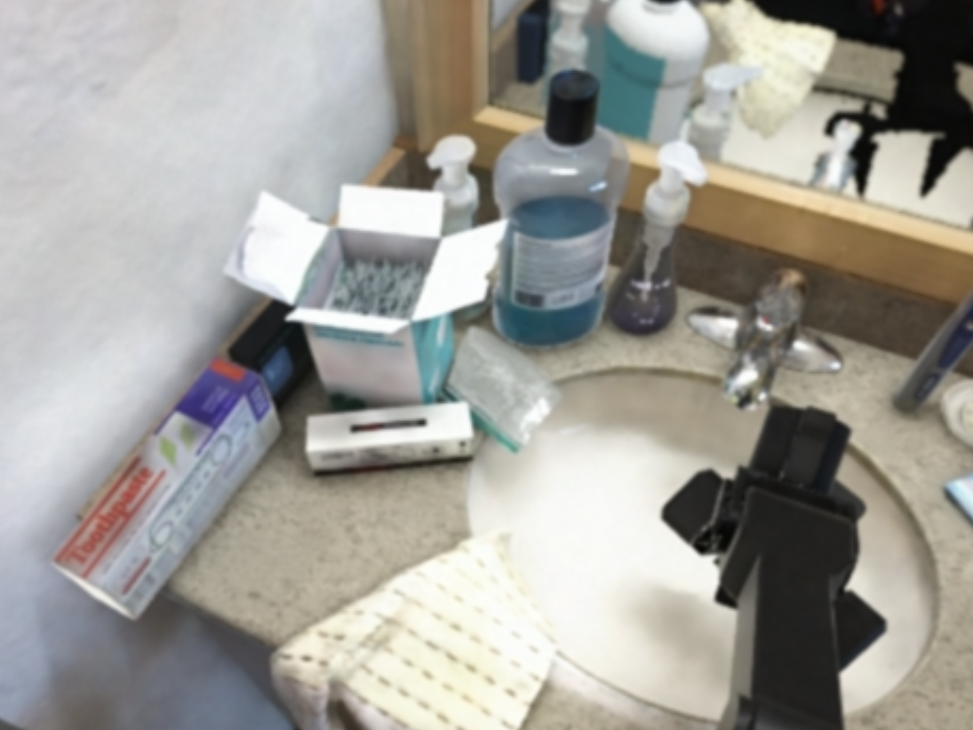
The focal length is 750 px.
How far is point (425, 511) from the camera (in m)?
0.699
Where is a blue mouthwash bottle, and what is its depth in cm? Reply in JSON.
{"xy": [564, 267], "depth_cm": 70.5}
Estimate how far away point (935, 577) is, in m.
0.651
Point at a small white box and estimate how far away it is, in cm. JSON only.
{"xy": [374, 445], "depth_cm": 68.9}
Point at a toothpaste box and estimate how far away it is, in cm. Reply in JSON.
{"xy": [165, 509], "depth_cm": 60.6}
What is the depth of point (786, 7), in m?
0.596
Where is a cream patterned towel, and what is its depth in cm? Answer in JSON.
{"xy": [447, 662], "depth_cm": 60.3}
